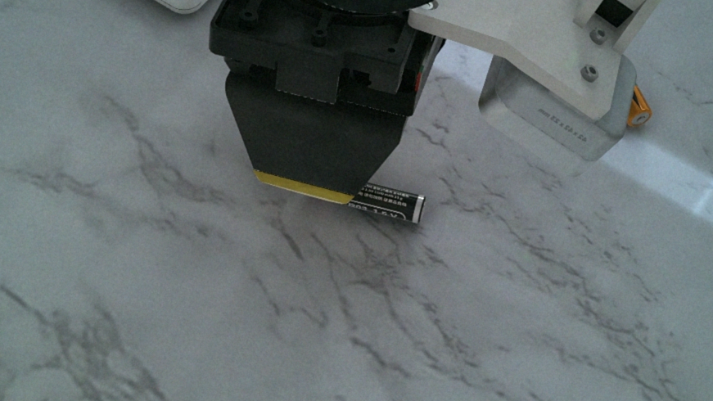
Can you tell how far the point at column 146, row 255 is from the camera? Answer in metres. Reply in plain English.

Looking through the camera, the point at column 146, row 255 is about 0.577 m away.

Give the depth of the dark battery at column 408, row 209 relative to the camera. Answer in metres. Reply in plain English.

The camera is separated from the dark battery at column 408, row 209 by 0.582 m.

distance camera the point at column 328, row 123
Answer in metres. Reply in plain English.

The point at column 328, row 123 sits 0.528 m from the camera.

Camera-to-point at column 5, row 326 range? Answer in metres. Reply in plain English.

The estimated depth of the point at column 5, row 326 from the camera is 0.560 m.

